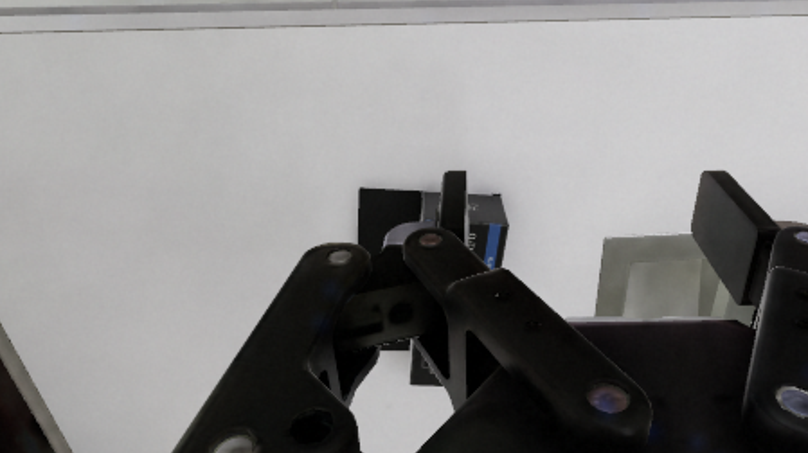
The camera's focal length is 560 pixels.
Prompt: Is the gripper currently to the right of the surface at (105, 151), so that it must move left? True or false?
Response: true

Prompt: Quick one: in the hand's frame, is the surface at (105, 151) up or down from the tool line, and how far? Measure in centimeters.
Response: down 2.2 cm

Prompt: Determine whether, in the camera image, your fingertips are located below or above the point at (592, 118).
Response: below

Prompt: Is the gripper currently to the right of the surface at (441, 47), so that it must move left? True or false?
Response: true

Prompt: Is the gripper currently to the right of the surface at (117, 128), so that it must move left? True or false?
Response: true

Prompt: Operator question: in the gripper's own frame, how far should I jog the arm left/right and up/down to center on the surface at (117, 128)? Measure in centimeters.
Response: left 19.5 cm and down 1.1 cm

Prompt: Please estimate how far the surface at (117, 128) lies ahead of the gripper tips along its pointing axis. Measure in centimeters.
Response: approximately 9.0 cm

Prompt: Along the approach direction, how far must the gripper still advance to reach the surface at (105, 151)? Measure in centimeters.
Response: approximately 9.0 cm

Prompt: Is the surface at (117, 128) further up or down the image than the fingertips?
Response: up

